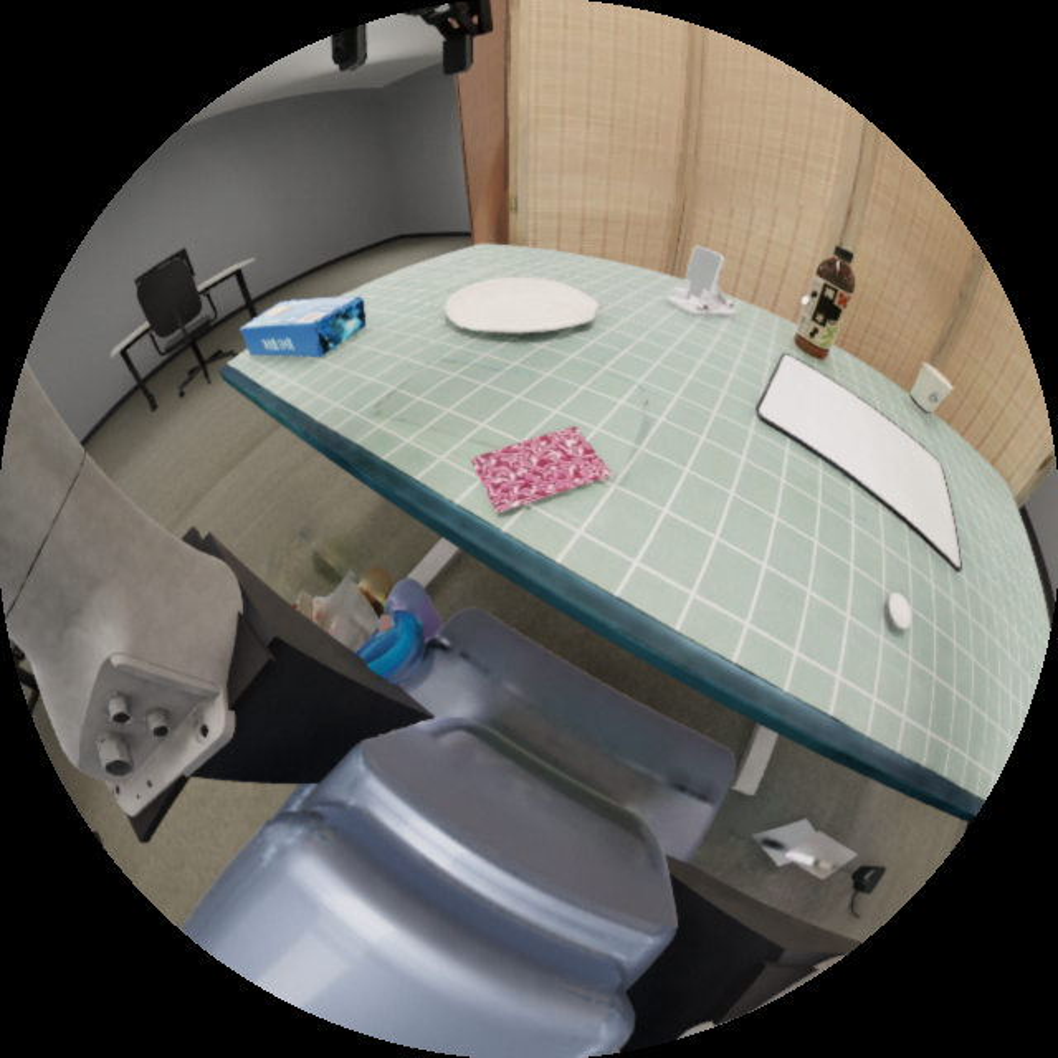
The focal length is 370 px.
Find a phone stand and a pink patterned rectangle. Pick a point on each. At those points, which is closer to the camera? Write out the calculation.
Phone stand: at (706, 300), depth ~ 41.9 cm
Pink patterned rectangle: at (505, 483), depth ~ 24.3 cm
Comparison: 24.3 < 41.9
Answer: pink patterned rectangle
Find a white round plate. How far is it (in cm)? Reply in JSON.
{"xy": [516, 313], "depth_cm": 41.3}
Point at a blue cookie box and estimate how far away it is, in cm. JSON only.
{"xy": [285, 324], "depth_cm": 35.2}
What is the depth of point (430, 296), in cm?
48.1
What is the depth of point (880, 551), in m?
0.20
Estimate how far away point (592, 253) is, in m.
0.78
